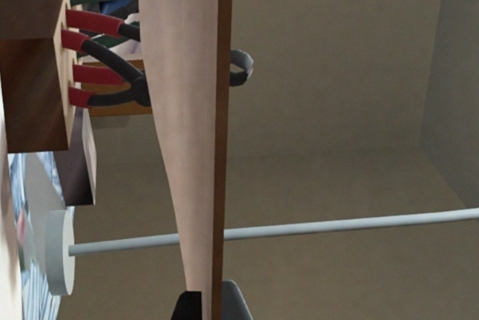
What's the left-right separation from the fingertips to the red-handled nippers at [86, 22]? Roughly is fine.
Left 8 cm
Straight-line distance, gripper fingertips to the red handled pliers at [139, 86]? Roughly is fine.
32 cm
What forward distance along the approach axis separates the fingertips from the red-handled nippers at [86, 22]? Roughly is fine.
34 cm
